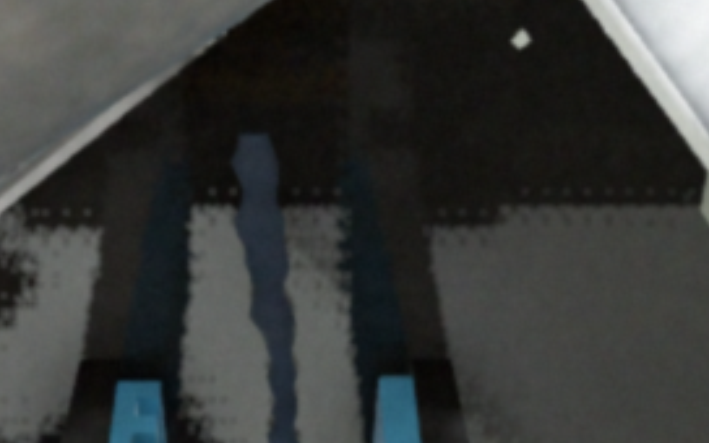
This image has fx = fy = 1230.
If I'm looking through this camera, how far away is the point at 413,384? Use a full sentence. Along the camera's viewing axis, the point at 413,384 is 109 millimetres out.
how far away is the long thin dark strip at 261,256 from the camera in this shot
Use a full sentence. Looking through the camera, the long thin dark strip at 261,256 is about 104 millimetres away.
Can you tell how far the point at 277,181 is from the camera? Use a full sentence. The distance between the lens and the point at 277,181 is 101 millimetres.
Between the long thin dark strip at 261,256 and the point at 168,368, how far is it? Use a full sentence. A string stretched from the point at 168,368 to the long thin dark strip at 261,256 would measure 16 millimetres.
Looking at this photo, what's the depth of the point at 457,405? Use a full sentence. Along the camera's viewing axis, the point at 457,405 is 107 millimetres out.
In this photo, does the point at 168,368 lie less than 49 millimetres from the point the shot was taken from? (yes/no) No.
What is the Euclidean distance between the point at 259,35 and the point at 342,212? Use a full sentence. The Euclidean distance from the point at 259,35 to the point at 342,212 measures 17 millimetres.
Find the depth of the point at 342,212. Use a full sentence. From where the picture was taken, the point at 342,212 is about 104 millimetres away.
